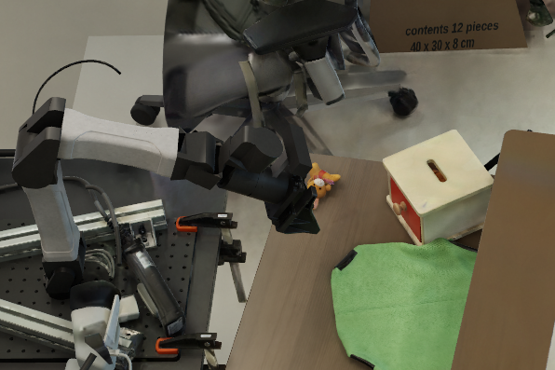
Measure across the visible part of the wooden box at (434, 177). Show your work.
Physical size ≈ 18.2 cm
Opposite edges: (420, 143), (460, 237)
Size in the image = sqrt((460 - 420)^2 + (237 - 143)^2) = 102 px
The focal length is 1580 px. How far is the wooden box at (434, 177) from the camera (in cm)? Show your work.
Distance from the camera = focal length * physical size / size in the image = 1580 * 18.2 / 102 = 281.9 cm
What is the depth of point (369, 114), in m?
4.027
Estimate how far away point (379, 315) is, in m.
2.721
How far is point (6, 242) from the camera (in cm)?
276.2
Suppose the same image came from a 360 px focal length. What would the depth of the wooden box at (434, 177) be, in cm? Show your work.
Distance from the camera = focal length * physical size / size in the image = 360 * 18.2 / 102 = 64.2 cm
